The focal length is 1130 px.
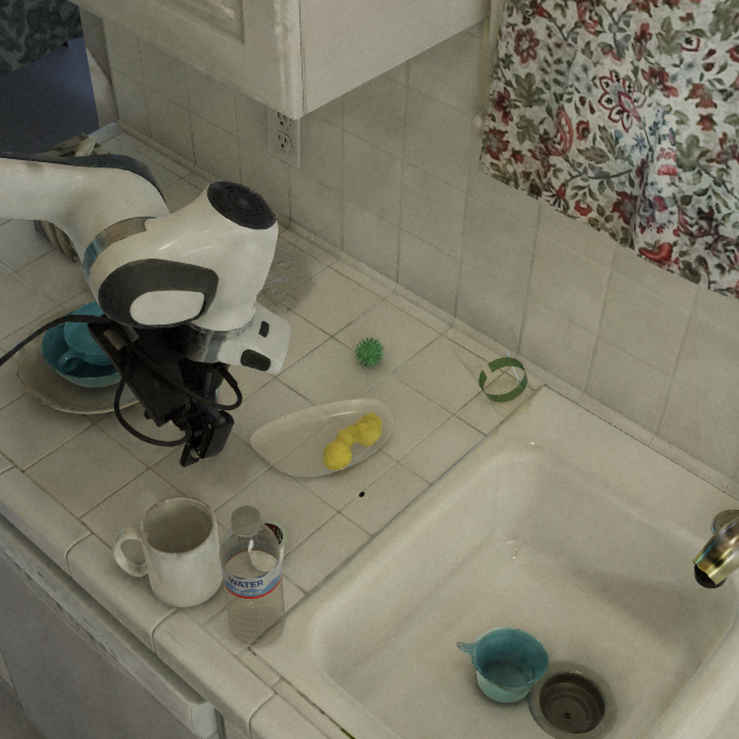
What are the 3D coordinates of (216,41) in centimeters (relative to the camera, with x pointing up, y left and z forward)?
(33.1, 15.5, 114.4)

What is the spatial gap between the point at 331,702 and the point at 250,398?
0.466 m

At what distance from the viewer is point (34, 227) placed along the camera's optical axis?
5.838ft

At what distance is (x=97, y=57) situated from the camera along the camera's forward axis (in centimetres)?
192.6

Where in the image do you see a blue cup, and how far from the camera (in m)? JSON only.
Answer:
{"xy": [519, 662], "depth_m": 1.455}

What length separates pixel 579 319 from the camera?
1456 mm

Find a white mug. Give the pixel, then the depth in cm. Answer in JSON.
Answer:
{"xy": [186, 566], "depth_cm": 122.8}

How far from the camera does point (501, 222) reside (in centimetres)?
146.0

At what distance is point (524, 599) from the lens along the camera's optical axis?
153.6 cm

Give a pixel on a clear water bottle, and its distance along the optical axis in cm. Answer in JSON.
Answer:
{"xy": [255, 594], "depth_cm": 117.1}

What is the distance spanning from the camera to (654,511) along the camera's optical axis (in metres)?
1.394

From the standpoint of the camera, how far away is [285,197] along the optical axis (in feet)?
5.779

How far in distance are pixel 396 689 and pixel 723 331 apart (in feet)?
1.961

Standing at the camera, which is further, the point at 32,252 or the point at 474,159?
the point at 32,252

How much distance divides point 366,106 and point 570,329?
0.404m

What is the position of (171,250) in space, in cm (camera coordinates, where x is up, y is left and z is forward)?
(10.7, 17.9, 102.0)

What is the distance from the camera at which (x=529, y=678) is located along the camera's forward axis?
1445 millimetres

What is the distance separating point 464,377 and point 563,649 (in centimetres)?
38.4

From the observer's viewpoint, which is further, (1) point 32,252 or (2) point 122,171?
(1) point 32,252

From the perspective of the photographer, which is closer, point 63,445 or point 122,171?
point 122,171
